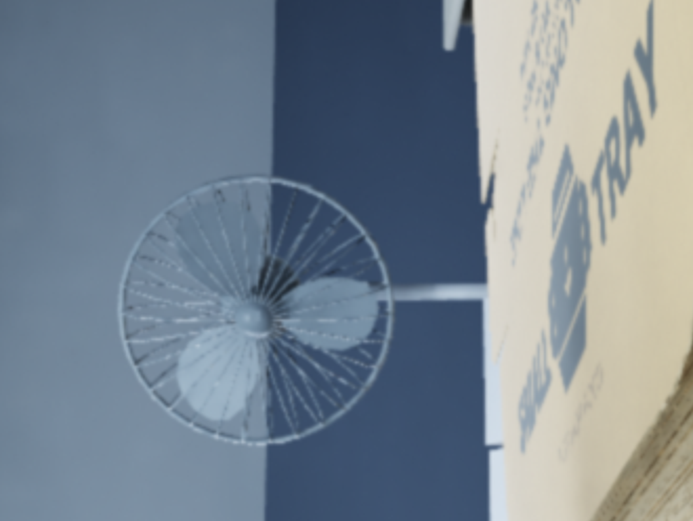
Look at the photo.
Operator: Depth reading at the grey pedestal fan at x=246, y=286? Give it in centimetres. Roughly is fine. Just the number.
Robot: 210
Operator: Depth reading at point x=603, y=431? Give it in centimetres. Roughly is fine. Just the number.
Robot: 17
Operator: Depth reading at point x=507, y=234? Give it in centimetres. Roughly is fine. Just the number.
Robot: 29
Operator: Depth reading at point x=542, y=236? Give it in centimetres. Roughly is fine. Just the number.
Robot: 23
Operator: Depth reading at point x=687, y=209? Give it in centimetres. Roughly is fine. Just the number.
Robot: 13
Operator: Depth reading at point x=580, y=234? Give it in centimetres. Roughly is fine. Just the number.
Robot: 19
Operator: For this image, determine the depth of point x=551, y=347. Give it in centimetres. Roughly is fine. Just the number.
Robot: 22
